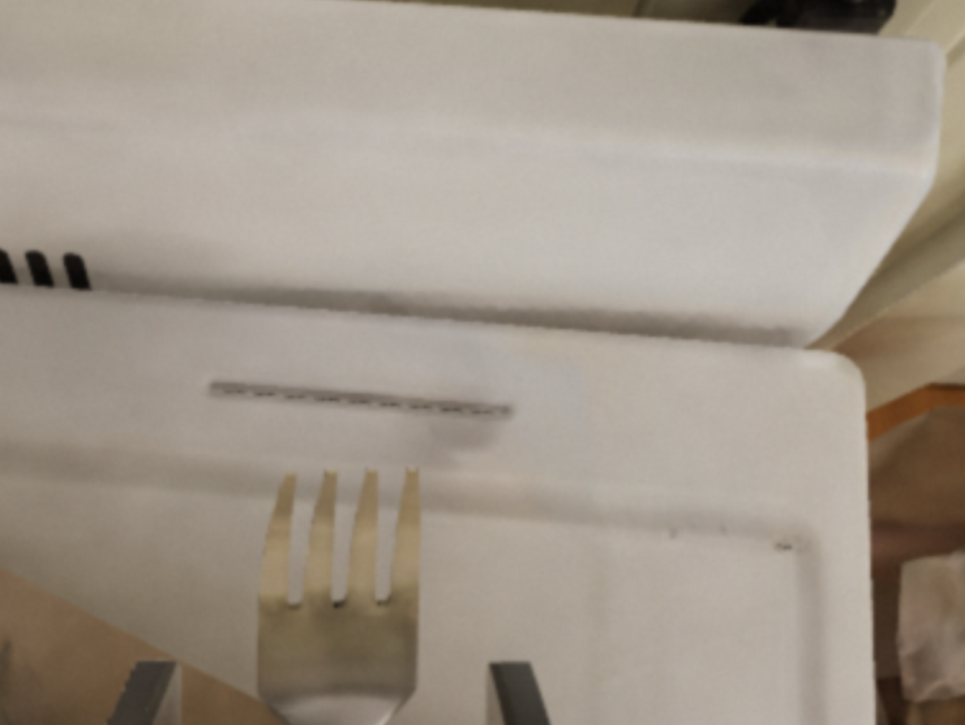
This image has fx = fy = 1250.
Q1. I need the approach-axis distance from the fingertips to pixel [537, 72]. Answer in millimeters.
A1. ~123 mm.

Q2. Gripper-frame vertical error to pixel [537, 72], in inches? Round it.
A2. 4 in up.

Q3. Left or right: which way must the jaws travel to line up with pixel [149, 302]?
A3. Left.

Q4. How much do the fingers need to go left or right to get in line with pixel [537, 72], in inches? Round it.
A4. 2 in to the right.

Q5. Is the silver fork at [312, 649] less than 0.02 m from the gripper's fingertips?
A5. Yes.

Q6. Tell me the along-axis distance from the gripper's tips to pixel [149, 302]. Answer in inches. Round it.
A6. ~6 in.

